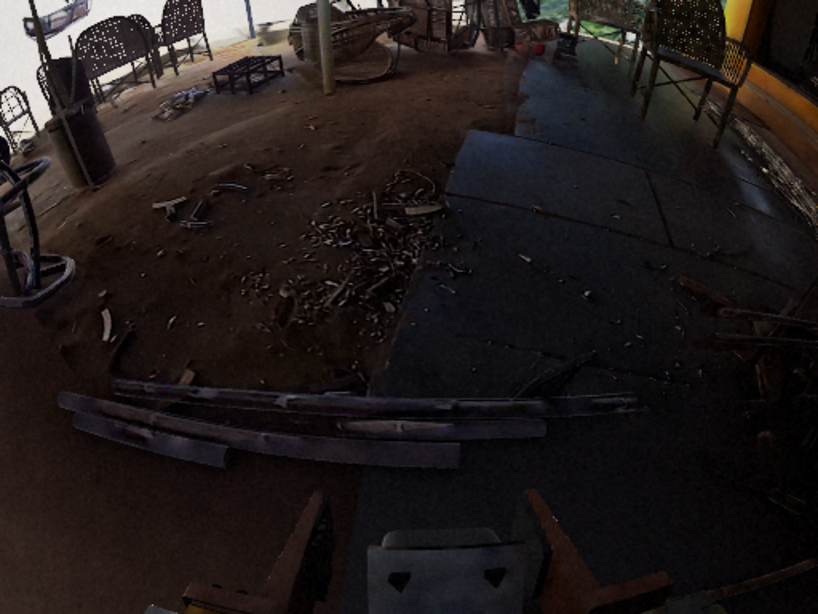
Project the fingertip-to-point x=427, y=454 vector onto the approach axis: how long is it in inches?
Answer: 15.5 inches or so.
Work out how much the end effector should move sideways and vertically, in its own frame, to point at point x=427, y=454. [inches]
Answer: It's 0.8 inches right and 7.7 inches down in the gripper's frame.
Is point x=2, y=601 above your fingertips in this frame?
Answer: No.
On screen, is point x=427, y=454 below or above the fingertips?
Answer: In the shot, point x=427, y=454 is above the fingertips.
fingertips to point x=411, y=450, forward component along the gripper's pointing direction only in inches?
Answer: 15.8 inches ahead.
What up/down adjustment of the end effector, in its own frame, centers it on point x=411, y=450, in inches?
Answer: It's 7.5 inches down.
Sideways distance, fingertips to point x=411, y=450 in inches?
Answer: Roughly 0.1 inches left.
